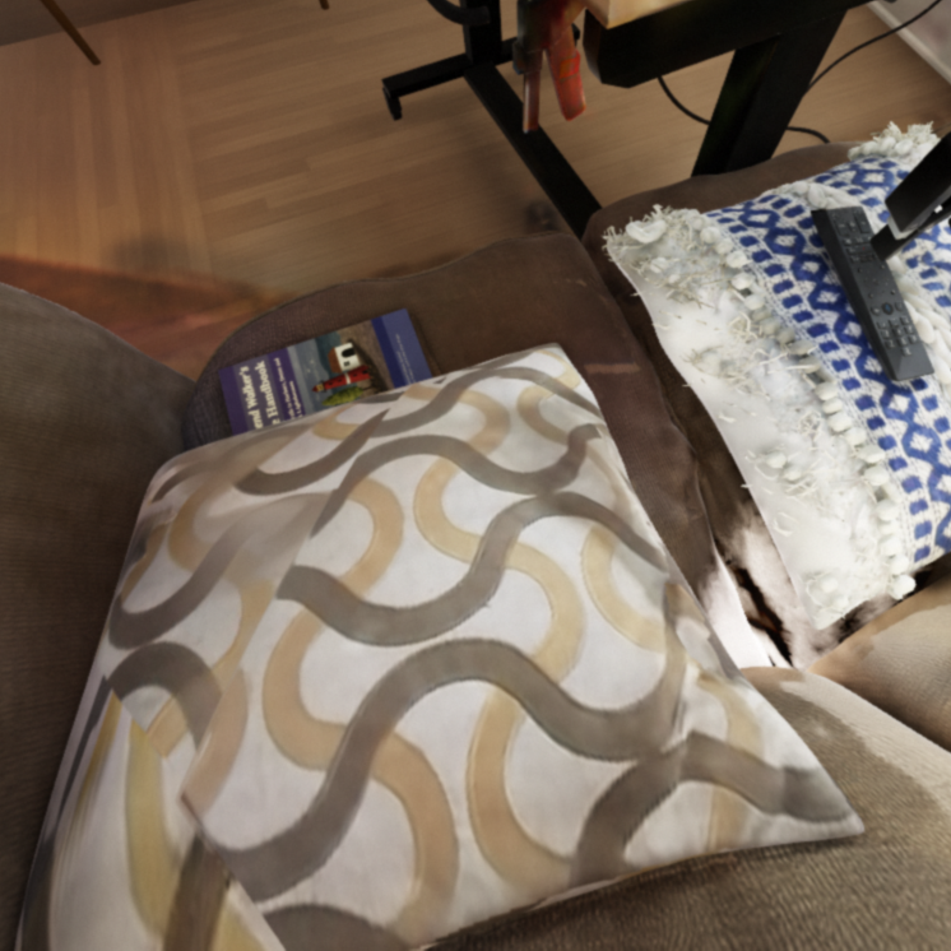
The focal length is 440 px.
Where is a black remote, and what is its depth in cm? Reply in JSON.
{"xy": [898, 329], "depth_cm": 38.6}
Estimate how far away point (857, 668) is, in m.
0.383
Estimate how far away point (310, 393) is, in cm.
50.7
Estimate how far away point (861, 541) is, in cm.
36.9
